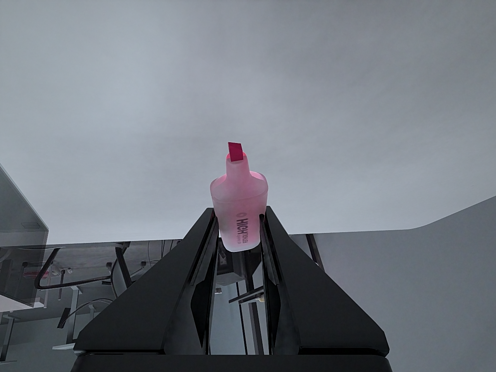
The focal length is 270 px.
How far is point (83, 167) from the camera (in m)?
0.24
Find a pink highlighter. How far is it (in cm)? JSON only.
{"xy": [247, 196], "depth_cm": 10.4}
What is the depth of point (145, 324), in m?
0.06
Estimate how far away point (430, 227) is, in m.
1.03
